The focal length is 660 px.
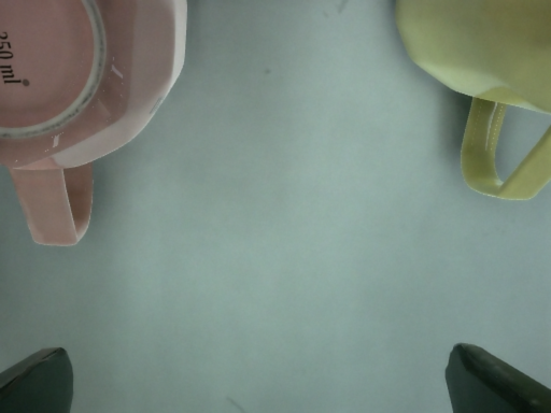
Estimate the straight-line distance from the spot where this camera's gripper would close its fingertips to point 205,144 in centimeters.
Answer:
15.2

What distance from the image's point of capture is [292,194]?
0.962 ft

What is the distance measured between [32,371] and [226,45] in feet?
0.581

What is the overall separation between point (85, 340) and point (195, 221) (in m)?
0.077

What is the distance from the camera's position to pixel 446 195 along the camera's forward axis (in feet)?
0.991

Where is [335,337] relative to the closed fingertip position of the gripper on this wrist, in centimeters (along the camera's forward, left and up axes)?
(17.5, -3.2, -3.4)

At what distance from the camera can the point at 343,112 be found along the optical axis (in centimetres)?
28.5

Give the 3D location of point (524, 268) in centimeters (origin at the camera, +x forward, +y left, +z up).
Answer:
(31.8, -12.1, -3.0)

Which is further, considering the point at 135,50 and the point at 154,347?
the point at 154,347

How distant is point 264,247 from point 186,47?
0.310 feet

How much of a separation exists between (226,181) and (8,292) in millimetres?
109

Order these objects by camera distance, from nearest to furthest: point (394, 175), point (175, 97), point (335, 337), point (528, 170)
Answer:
point (528, 170)
point (175, 97)
point (394, 175)
point (335, 337)

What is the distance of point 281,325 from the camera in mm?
313

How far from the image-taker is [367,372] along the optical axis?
32.6cm

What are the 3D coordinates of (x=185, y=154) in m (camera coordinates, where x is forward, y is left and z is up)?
(0.282, 0.039, 0.022)

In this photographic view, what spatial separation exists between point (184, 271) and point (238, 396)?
0.234 feet

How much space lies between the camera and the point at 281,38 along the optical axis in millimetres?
272

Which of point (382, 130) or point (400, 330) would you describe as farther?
point (400, 330)

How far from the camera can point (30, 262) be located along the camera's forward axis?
289 mm

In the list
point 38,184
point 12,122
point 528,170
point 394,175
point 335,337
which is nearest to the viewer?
point 12,122

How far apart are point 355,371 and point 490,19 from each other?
0.191 m

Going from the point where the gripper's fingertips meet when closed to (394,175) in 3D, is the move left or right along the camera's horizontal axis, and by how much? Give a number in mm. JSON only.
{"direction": "right", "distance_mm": 57}

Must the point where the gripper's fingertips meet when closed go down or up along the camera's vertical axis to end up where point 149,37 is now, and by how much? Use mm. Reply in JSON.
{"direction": "up", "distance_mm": 73}

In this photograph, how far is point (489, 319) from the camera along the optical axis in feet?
1.066

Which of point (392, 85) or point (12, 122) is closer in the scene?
point (12, 122)

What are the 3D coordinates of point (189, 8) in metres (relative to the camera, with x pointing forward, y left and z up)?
(0.265, 0.034, 0.080)

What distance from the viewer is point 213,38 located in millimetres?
269
